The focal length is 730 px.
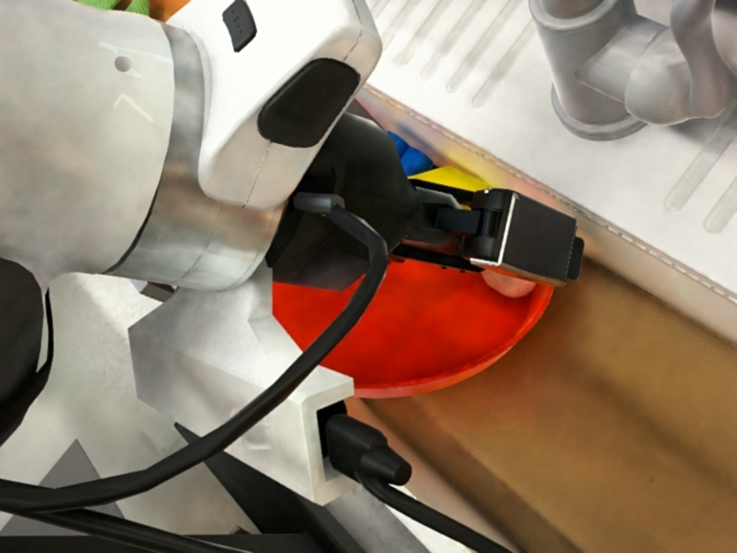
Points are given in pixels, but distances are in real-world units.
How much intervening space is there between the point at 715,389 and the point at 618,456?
0.058m

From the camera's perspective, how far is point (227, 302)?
26.8 cm

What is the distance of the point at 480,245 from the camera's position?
278 millimetres

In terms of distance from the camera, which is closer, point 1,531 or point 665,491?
point 665,491

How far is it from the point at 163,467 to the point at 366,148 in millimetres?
152

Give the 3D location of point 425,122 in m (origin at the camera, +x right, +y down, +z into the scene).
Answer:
(0.030, -0.082, 0.387)

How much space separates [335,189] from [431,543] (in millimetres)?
165

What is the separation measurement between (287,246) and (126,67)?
81 mm

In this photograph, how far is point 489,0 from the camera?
0.380 m

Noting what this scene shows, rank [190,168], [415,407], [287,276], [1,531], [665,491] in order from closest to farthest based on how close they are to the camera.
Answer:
[190,168] < [287,276] < [665,491] < [415,407] < [1,531]

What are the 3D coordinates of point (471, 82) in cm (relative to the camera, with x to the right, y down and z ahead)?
(5.2, -9.8, 37.0)

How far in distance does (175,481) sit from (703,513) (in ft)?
2.912

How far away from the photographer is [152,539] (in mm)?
166

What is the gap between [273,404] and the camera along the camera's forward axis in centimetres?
17.7

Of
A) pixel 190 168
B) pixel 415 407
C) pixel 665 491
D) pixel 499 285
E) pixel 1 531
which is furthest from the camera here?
pixel 1 531

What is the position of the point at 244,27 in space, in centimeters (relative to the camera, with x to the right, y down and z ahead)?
(-3.8, -7.6, 22.3)

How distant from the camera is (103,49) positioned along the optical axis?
0.209m

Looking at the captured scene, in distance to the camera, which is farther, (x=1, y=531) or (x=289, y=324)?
(x=1, y=531)

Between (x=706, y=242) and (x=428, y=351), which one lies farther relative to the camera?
(x=428, y=351)

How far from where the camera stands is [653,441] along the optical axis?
0.365 meters

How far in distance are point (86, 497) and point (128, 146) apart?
0.098 m

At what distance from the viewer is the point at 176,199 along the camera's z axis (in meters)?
0.221

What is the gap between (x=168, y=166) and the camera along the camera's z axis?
21.6 centimetres
